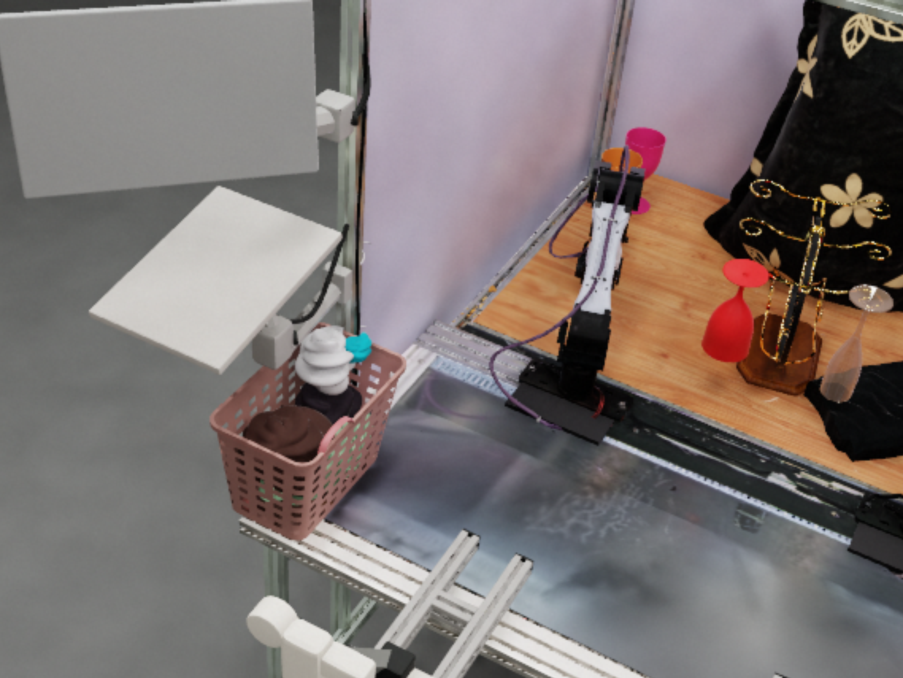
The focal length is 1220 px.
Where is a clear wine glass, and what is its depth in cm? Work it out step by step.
Pixel: (841, 378)
Opposite edges: (825, 396), (876, 287)
Apparent span = √((876 - 825)² + (396 - 287)²) = 120 px
Physical span ≈ 21.5 cm
Distance = focal length · physical span / apparent span = 1220 · 21.5 / 120 = 218.6 cm
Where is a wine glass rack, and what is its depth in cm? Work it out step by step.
Pixel: (797, 351)
Opposite edges: (787, 393), (823, 198)
Apparent span = √((823 - 787)² + (393 - 198)²) = 198 px
Physical span ≈ 35.4 cm
Distance = focal length · physical span / apparent span = 1220 · 35.4 / 198 = 218.1 cm
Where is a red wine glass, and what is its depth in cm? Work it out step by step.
Pixel: (724, 335)
Opposite edges: (720, 361), (750, 260)
Apparent span = √((750 - 720)² + (361 - 260)²) = 105 px
Physical span ≈ 18.3 cm
Distance = focal length · physical span / apparent span = 1220 · 18.3 / 105 = 212.6 cm
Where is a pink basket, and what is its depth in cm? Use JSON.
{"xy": [229, 439], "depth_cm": 177.4}
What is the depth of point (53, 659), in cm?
257.6
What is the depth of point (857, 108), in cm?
215.9
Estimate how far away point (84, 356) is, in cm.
330.6
